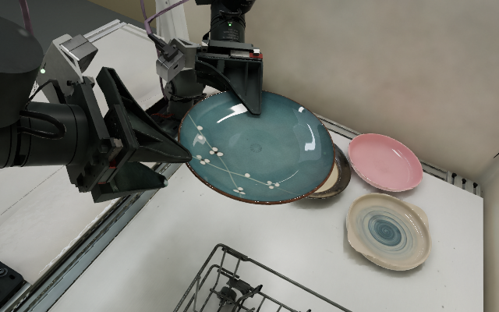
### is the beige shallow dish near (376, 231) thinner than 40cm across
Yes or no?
yes

